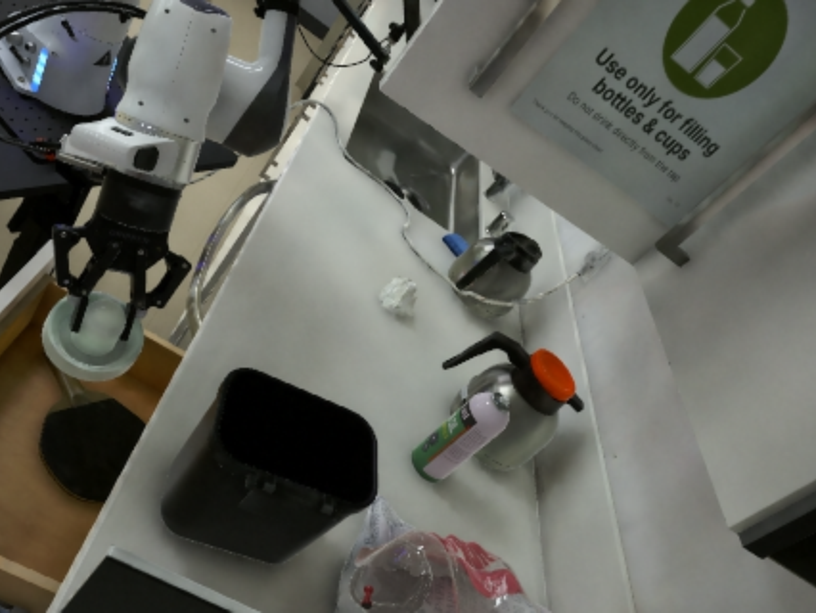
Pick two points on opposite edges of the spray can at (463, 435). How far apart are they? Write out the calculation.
Real span ≈ 6.2 cm
Opposite edges: (448, 418), (476, 451)
Apparent span = √((476 - 448)² + (451 - 418)²) = 43 px
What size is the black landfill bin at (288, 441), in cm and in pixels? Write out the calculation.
Real span ≈ 19.4 cm
Opposite edges: (188, 440), (358, 513)
Apparent span = √((358 - 188)² + (513 - 440)²) = 185 px
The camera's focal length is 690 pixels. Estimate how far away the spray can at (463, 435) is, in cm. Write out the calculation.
Distance = focal length · real span / apparent span = 690 · 6.2 / 43 = 99.5 cm
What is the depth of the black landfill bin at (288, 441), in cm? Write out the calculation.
Distance = focal length · real span / apparent span = 690 · 19.4 / 185 = 72.4 cm
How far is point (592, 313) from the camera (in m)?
1.356
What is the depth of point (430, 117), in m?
0.616
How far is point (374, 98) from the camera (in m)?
2.254
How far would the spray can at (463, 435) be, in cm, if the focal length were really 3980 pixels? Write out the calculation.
Distance = focal length · real span / apparent span = 3980 · 6.2 / 43 = 573.9 cm
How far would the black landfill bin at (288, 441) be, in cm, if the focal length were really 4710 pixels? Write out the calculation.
Distance = focal length · real span / apparent span = 4710 · 19.4 / 185 = 493.9 cm
